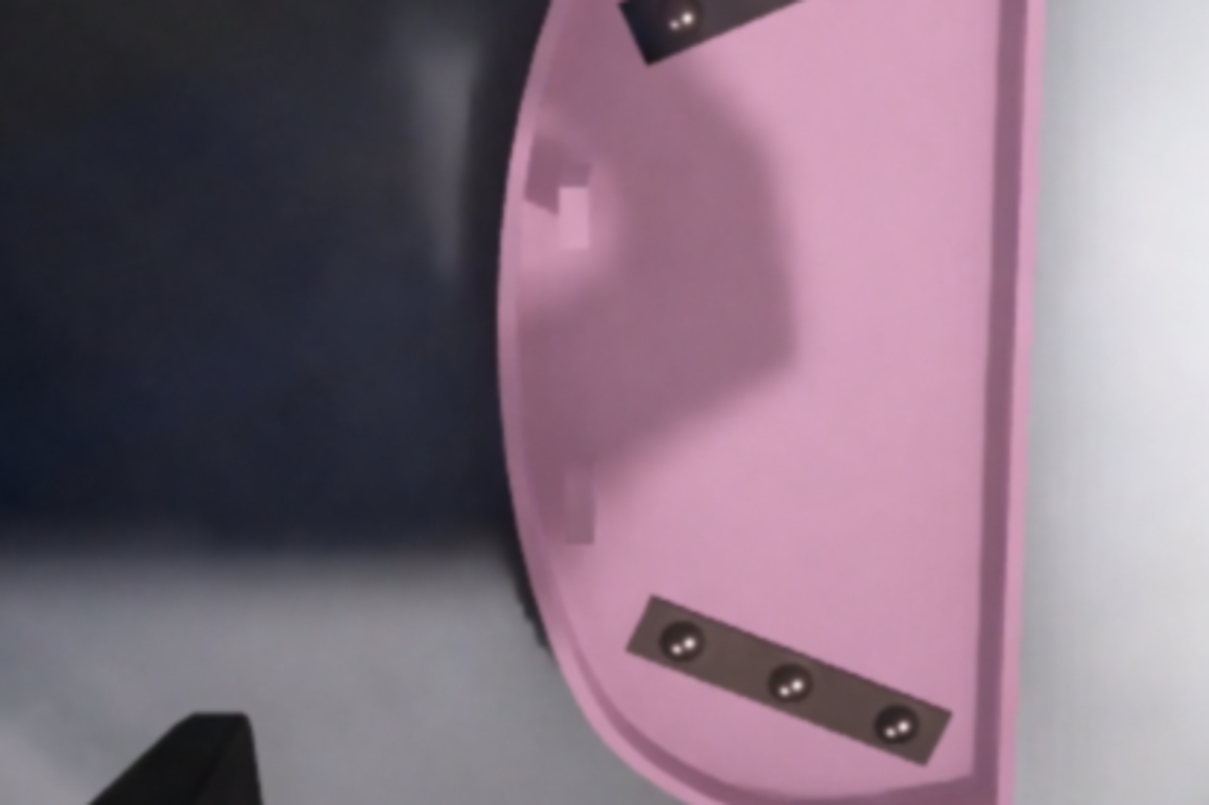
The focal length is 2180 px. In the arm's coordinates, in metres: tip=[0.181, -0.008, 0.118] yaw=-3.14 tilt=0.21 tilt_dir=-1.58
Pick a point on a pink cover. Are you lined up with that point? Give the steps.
Pink cover: pixel (701, 399)
Where the gripper would land: (732, 480)
Error right in the image ≈ -0.002 m
Error up in the image ≈ 0.005 m
Image right, in the arm's axes = (cos(yaw), sin(yaw)) = (cos(-3.14), sin(-3.14)) = (-1.000, -0.002)
Image up, in the arm's axes = (-sin(yaw), cos(yaw)) = (0.002, -1.000)
Move = error right · image right + error up · image up = -0.002 · (-1.000, -0.002) + 0.005 · (0.002, -1.000) = (0.002, -0.005) m
Target = tip + move = (0.181, -0.008) + (0.002, -0.005) = (0.183, -0.013) m
Distance to move = √(0.002² + (-0.005)²) = 0.005 m
Lined up (within 0.02 m)? 0.005 < 0.02, so yes
